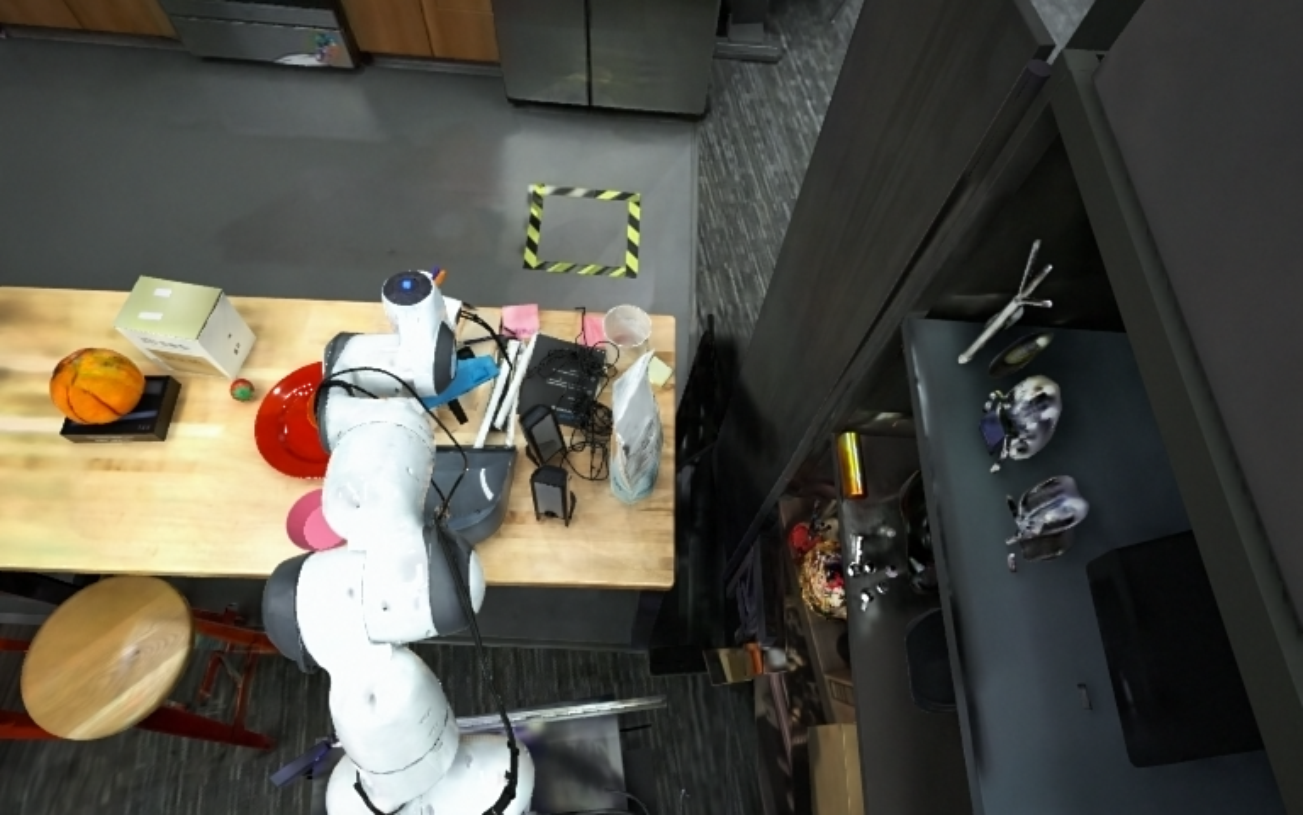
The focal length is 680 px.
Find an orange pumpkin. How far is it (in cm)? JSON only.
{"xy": [106, 377], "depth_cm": 123.2}
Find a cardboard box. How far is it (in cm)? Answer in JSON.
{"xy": [148, 316], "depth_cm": 126.1}
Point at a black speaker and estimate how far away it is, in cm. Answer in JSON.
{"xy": [543, 483], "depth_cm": 114.1}
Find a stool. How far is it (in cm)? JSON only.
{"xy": [73, 688], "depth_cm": 139.3}
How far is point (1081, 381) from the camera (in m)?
0.888
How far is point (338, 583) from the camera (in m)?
0.666
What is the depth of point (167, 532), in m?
1.239
